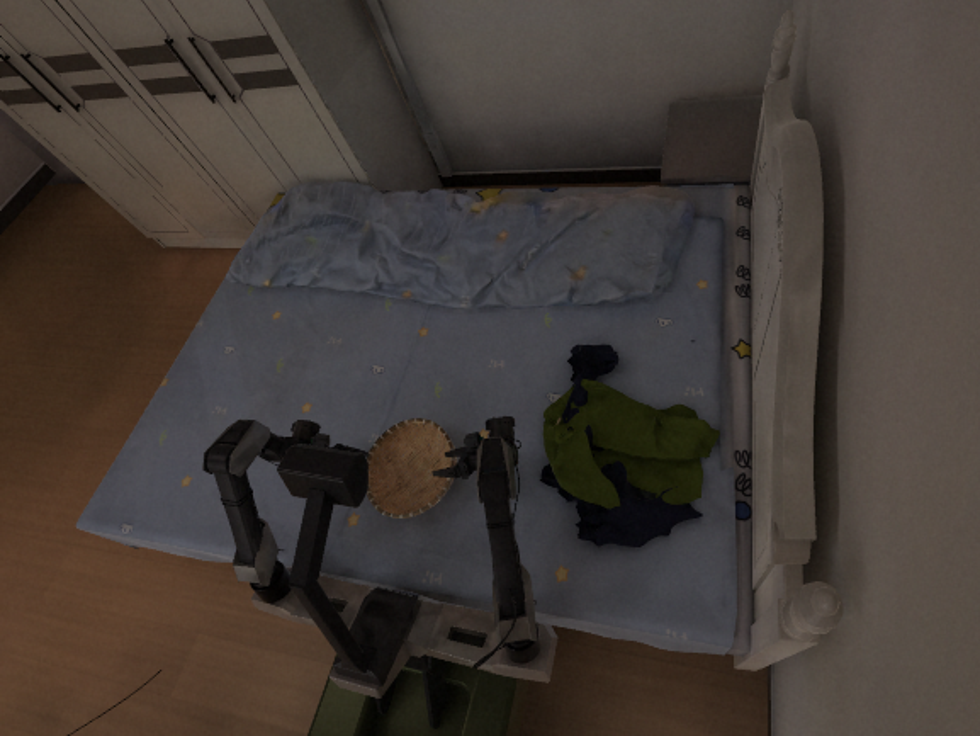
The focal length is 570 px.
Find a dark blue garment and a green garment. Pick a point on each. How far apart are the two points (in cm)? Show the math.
Dark blue garment: pixel (642, 514), depth ≈ 141.6 cm
Green garment: pixel (670, 451), depth ≈ 150.1 cm
Gap across the image ≈ 16.3 cm
Depth gap = 150.1 − 141.6 = 8.5 cm
Distance = √(gap across the image² + depth gap²) = √(16.3² + 8.5²) = 18.4 cm
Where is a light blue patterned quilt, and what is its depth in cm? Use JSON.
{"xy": [422, 262], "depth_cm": 208.0}
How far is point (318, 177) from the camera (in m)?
2.417
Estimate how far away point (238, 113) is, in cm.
218.8
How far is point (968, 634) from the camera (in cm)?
48.2
